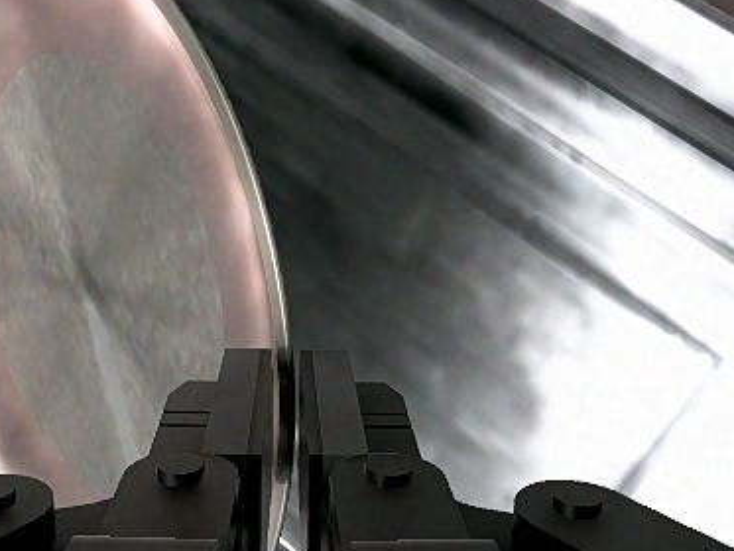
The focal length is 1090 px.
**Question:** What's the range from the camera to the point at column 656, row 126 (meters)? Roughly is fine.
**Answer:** 0.20 meters

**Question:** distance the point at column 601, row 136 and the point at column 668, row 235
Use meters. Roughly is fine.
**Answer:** 0.02 meters

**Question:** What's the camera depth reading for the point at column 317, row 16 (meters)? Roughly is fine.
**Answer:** 0.23 meters

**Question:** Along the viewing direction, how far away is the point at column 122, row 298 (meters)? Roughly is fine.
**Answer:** 0.20 meters

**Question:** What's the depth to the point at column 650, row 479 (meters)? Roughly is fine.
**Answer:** 0.22 meters

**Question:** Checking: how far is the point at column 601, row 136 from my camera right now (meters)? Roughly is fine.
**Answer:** 0.20 meters

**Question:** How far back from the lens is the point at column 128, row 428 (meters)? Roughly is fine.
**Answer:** 0.21 meters

